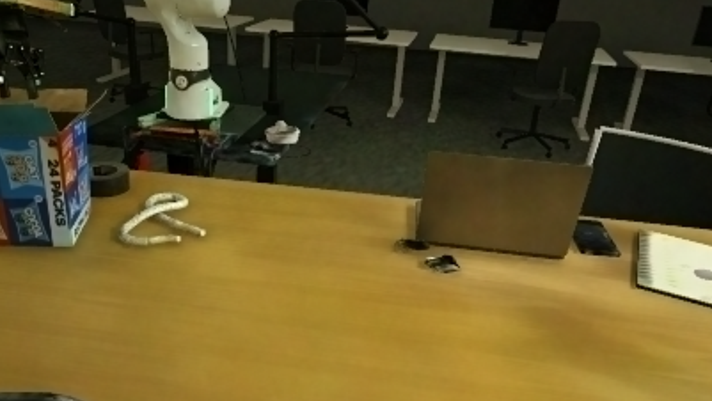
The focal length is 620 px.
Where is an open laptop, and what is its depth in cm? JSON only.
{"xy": [538, 196], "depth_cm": 121.9}
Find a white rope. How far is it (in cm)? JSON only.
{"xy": [157, 210], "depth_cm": 135.7}
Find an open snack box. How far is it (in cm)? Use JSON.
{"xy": [11, 185], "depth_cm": 117.5}
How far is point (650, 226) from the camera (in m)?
1.484
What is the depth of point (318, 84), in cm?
249.0
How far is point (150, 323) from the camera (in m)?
1.017
